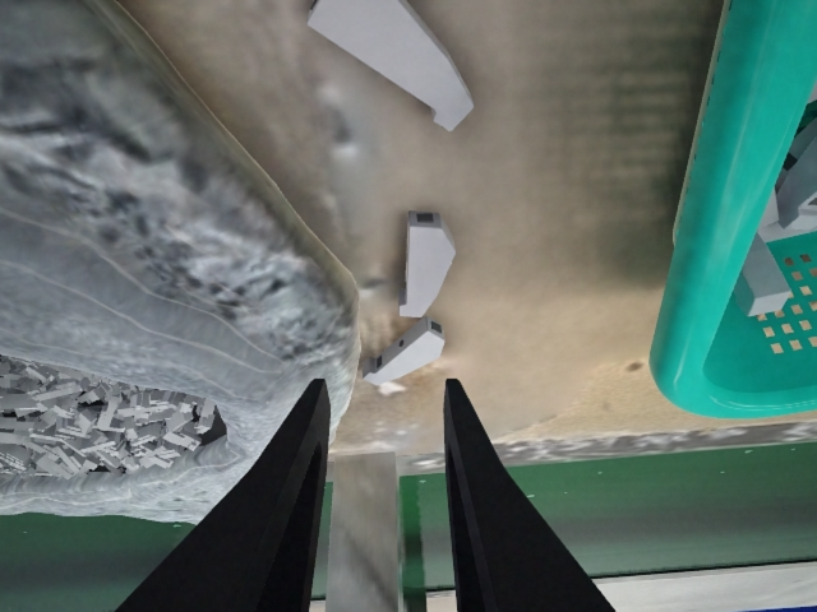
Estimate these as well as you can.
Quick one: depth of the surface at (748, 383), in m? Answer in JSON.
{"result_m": 0.138}
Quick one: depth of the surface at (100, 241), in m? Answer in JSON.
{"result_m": 0.108}
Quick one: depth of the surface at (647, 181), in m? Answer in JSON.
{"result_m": 0.140}
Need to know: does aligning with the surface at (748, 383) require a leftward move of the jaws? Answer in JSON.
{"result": false}
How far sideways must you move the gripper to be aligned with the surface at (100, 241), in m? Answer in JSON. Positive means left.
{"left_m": 0.067}
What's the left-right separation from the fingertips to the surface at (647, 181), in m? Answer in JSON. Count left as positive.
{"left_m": -0.080}
